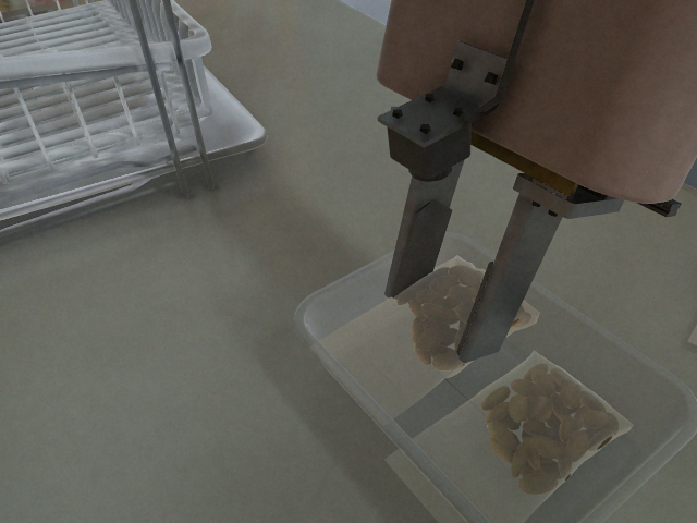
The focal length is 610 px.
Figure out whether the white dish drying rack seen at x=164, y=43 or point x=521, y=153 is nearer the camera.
Point x=521, y=153
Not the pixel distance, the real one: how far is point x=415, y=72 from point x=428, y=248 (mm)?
Approx. 89 mm
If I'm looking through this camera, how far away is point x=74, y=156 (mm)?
Approx. 438 mm
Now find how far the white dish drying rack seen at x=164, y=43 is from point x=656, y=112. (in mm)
Approx. 323 mm
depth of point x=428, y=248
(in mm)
Approx. 308 mm
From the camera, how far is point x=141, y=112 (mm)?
Approx. 473 mm
